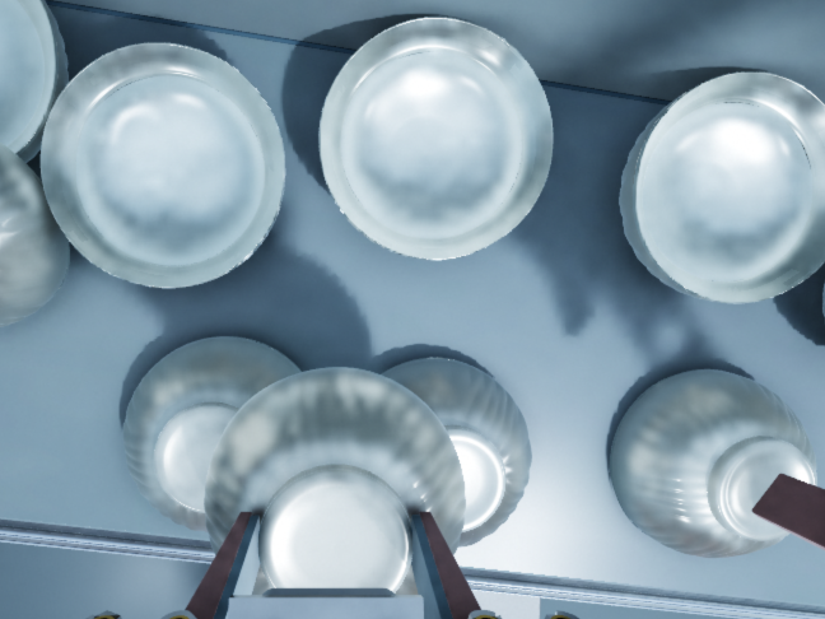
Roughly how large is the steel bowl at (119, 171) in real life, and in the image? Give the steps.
Physical span ≈ 11.7 cm
Opposite edges: (162, 43), (162, 287)
Span in the image = 287 - 43 = 244 px
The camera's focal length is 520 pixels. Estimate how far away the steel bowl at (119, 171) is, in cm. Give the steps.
Depth = focal length * physical span / span in the image = 520 * 11.7 / 244 = 24.9 cm
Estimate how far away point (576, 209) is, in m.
0.312
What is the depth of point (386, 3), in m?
0.249
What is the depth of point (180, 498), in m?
0.263
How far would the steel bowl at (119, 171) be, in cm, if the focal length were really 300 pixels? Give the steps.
Depth = focal length * physical span / span in the image = 300 * 11.7 / 244 = 14.4 cm
